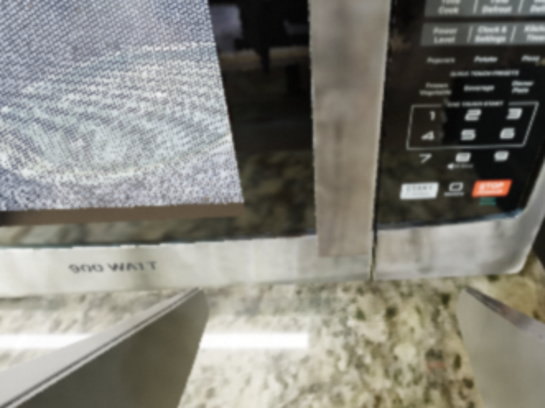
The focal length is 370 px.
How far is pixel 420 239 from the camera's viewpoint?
8.38 inches

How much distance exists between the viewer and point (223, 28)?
13.5 centimetres

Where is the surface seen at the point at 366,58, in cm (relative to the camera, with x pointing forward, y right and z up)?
(10.2, 3.0, 4.7)

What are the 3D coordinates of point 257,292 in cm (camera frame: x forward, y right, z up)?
(28.6, -0.2, -5.2)

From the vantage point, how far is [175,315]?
99 millimetres

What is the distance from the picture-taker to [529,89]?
0.14m

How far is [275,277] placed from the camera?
24.6 centimetres

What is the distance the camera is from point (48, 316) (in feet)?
0.99

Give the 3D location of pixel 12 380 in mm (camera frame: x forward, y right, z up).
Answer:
(65, -33, -21)

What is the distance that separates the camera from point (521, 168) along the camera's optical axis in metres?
0.17

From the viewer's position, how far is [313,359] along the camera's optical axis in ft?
0.82

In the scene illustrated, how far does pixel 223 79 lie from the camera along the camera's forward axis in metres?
0.15
